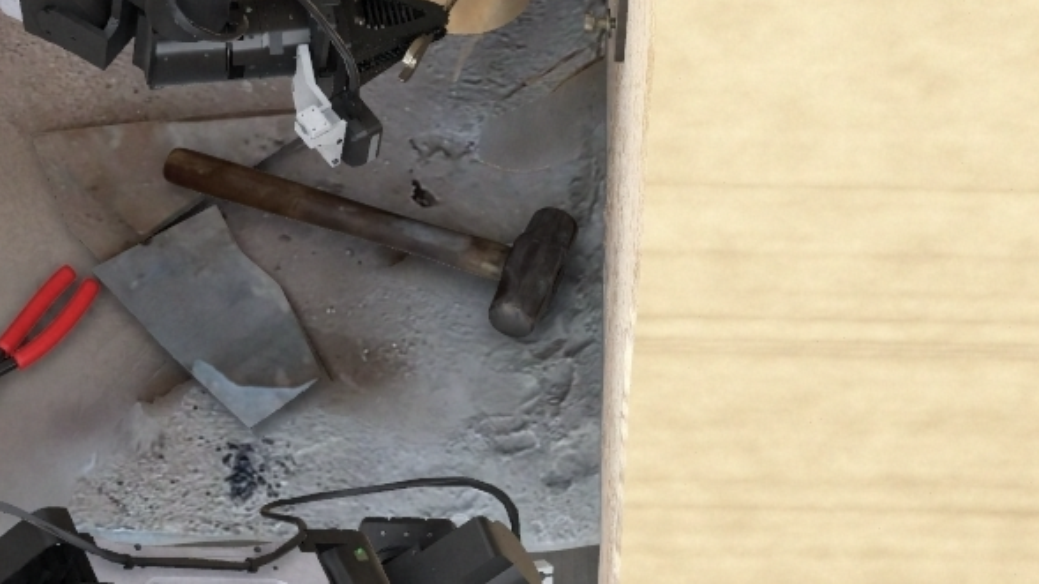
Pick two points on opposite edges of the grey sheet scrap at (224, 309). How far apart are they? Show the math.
Physical size: about 9.8 cm
Opposite edges: (167, 352), (269, 276)
Size in the image = sqrt((269 - 167)^2 + (352 - 276)^2) = 127 px
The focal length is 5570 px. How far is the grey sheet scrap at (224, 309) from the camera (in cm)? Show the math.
Depth = focal length * physical size / size in the image = 5570 * 9.8 / 127 = 429.8 cm
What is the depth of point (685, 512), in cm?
374.8
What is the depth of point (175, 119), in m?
4.289
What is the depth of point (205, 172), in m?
4.224
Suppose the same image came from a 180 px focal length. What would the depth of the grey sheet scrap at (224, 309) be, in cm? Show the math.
Depth = focal length * physical size / size in the image = 180 * 9.8 / 127 = 13.9 cm
